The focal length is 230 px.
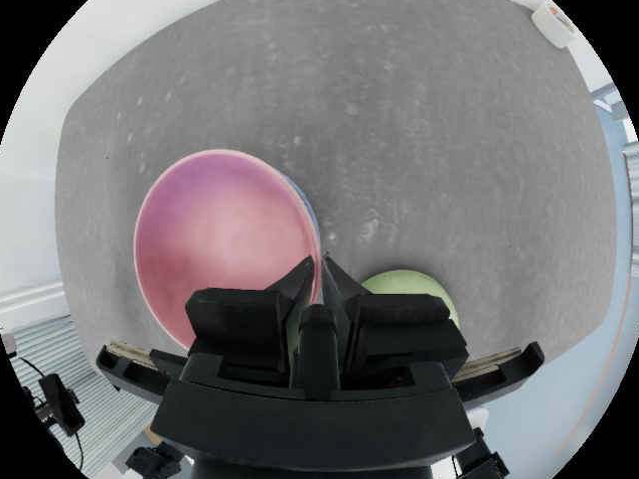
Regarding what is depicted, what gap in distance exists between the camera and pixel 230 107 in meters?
0.251

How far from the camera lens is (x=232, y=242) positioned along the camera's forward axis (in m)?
0.203

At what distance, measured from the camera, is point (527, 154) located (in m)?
0.215

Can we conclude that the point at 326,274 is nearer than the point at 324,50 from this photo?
Yes

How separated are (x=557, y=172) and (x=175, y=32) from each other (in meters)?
0.713

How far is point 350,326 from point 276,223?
0.458 ft

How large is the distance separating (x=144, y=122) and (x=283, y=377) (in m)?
0.420

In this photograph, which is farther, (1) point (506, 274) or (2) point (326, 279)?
(1) point (506, 274)

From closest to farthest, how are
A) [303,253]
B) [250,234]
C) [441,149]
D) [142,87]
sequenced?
1. [303,253]
2. [250,234]
3. [441,149]
4. [142,87]

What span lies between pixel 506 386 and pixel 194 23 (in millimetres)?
572

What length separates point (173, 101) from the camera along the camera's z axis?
258 mm

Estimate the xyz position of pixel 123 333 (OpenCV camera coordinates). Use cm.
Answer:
(-38.1, 18.3, 30.4)

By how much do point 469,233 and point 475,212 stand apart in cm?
2.7

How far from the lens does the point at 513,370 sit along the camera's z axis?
0.053m

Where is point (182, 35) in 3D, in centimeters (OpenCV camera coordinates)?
(-25.2, -37.4, 24.8)

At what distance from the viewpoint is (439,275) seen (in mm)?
243

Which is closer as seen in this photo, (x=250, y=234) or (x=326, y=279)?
(x=326, y=279)

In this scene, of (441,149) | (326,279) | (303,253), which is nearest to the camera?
(326,279)

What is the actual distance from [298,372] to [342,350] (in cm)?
4.3

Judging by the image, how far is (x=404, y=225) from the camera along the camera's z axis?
243mm

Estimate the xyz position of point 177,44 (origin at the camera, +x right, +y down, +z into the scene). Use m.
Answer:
(-0.256, -0.351, 0.250)

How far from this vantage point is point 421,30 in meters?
0.214

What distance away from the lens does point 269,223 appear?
19.5 cm
